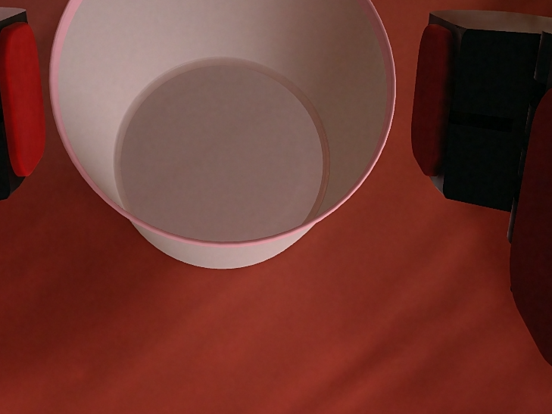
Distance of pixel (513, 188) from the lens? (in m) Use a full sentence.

The z-distance from the camera to pixel (513, 188) is 0.132m.

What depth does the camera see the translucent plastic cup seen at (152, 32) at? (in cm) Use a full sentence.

In this image, the depth of the translucent plastic cup seen at (152, 32) is roughly 21.8cm.

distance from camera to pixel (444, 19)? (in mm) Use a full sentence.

Pixel (444, 19) has a depth from the camera of 143mm.

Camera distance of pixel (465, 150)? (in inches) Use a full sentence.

From the viewpoint of this photo, pixel (465, 150) is 5.3in away.

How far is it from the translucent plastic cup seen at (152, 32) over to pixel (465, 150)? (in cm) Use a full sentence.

Measured point to point, the translucent plastic cup seen at (152, 32) and pixel (465, 150) are 13.0cm apart.

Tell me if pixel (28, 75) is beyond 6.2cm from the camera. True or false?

true

